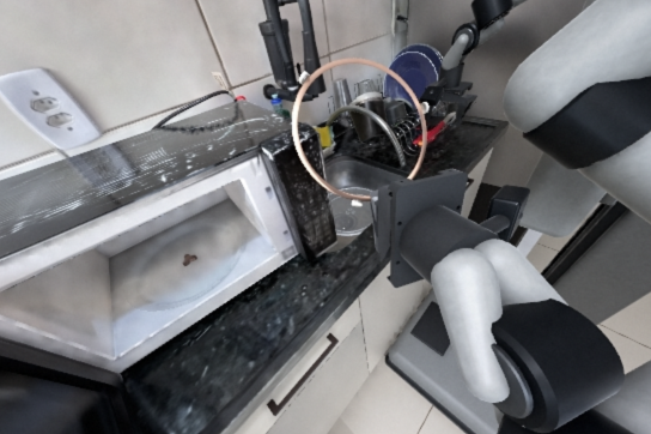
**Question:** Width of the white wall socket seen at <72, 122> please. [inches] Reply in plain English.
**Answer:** About 3.5 inches across.

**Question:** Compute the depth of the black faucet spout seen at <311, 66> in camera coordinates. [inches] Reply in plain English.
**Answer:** Looks like 18.5 inches.

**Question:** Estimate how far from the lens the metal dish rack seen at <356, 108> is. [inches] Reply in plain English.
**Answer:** I'd say 28.3 inches.

